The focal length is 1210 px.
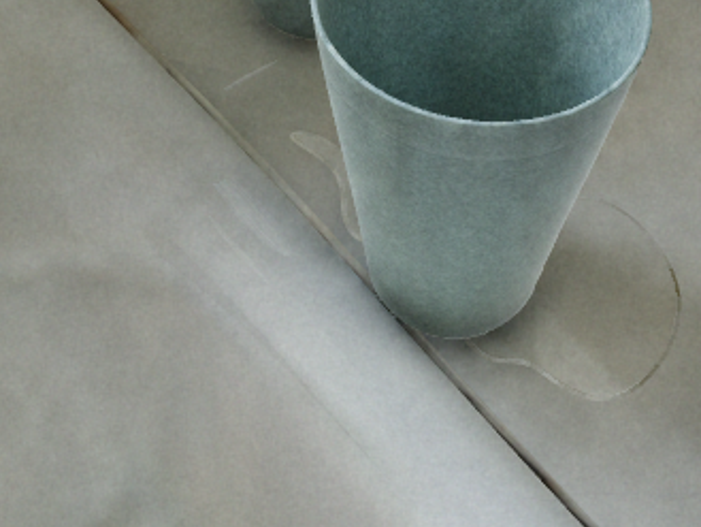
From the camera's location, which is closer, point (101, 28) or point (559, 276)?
point (559, 276)

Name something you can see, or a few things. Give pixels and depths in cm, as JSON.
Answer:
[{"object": "teal cup", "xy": [420, 1], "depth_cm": 35.9}]

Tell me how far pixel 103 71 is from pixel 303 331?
0.13 metres

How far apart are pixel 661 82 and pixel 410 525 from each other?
210mm

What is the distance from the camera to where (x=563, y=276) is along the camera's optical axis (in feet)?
1.35

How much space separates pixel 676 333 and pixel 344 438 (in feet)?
0.39

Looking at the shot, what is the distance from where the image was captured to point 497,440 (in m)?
0.37

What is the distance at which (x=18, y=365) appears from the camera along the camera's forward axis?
440mm

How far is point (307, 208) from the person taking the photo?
43.0 centimetres

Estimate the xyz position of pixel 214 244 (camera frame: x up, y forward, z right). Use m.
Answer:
(0.007, 0.401, -0.043)

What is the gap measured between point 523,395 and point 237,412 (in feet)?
0.32

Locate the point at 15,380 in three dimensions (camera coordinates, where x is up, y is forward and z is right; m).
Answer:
(-0.039, 0.444, -0.113)

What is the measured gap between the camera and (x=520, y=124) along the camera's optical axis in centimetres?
28.3

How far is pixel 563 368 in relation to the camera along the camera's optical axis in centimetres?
39.3

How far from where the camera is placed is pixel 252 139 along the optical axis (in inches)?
17.61

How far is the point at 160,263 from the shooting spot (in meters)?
0.41
